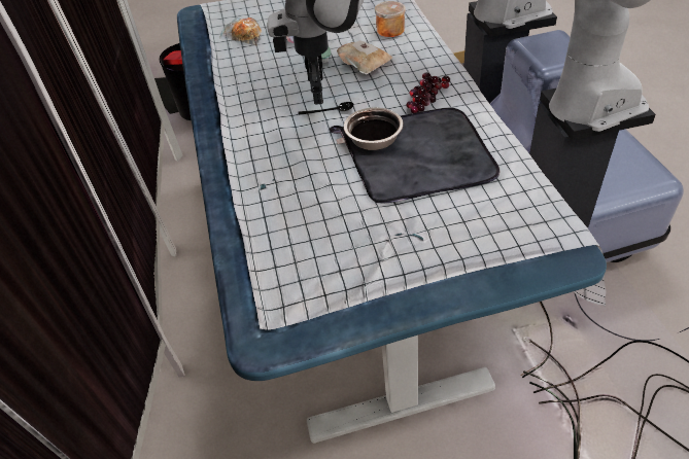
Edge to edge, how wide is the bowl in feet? It measures about 0.4 feet.
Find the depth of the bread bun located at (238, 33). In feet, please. It's 5.4 feet away.
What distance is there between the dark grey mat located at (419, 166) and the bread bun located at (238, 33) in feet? Approximately 2.5 feet.
